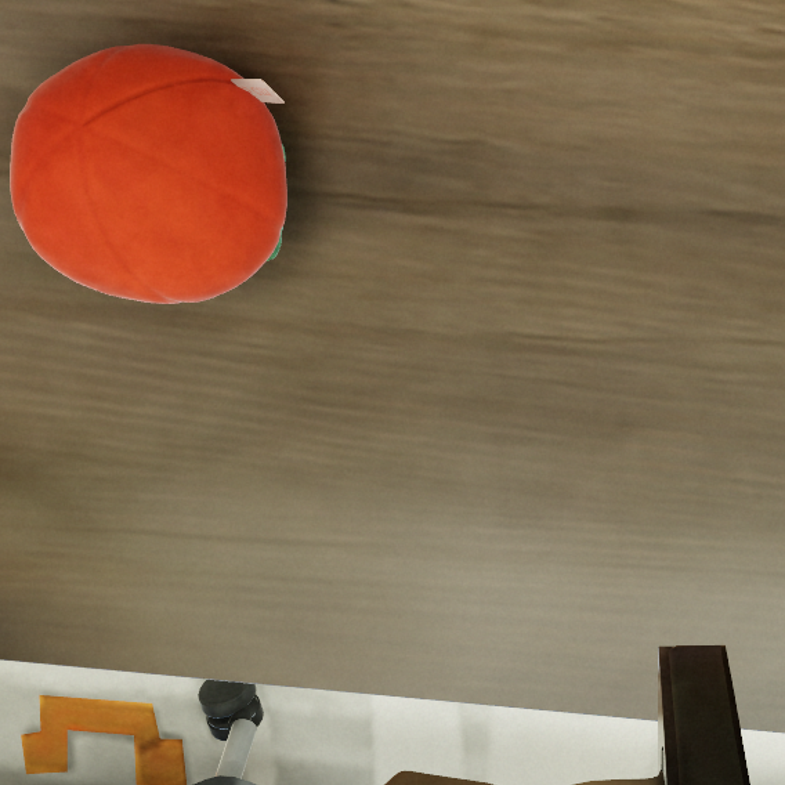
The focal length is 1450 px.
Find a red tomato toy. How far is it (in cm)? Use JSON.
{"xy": [131, 154], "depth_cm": 26.9}
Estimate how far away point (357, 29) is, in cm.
30.3
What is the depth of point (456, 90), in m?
0.309
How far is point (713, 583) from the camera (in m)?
0.374
